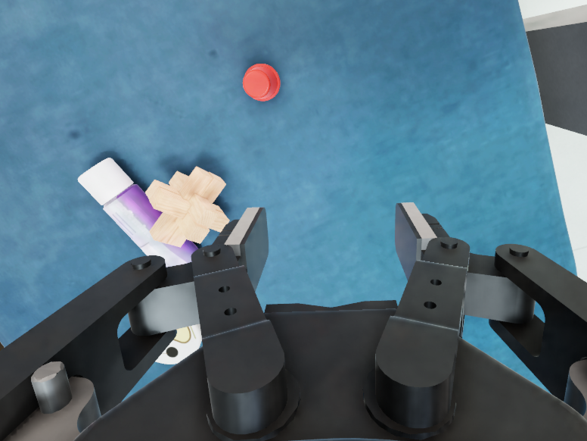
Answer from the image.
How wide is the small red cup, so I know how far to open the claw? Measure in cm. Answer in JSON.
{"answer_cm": 3.2}
